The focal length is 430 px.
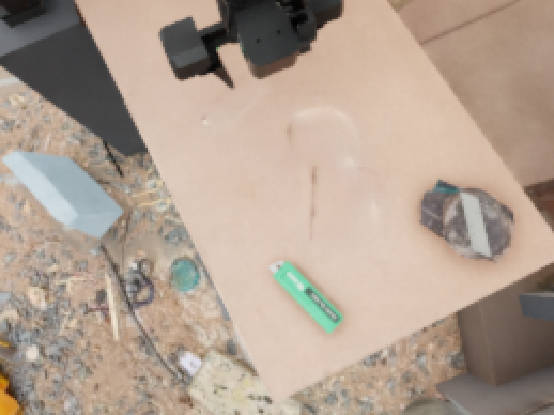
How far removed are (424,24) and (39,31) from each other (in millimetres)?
804

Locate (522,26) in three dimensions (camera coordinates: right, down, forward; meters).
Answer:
(0.538, -0.404, 0.960)

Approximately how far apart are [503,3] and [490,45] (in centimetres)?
11.1

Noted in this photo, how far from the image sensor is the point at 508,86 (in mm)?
953

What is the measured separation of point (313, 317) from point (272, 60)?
29.8cm

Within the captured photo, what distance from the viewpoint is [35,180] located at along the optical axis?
942 millimetres

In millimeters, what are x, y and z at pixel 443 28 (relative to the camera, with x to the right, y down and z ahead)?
(376, -411, 979)

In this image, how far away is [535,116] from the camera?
3.097 ft

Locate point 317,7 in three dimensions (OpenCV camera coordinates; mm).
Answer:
(39, -200, 417)

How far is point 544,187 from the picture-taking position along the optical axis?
0.932 meters

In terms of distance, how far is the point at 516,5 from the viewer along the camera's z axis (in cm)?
96.5

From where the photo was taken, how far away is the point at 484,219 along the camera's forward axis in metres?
0.519

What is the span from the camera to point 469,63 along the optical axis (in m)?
0.963

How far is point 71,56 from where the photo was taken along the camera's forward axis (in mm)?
660

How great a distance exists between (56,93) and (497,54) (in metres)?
0.914

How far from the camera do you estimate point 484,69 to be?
37.76 inches
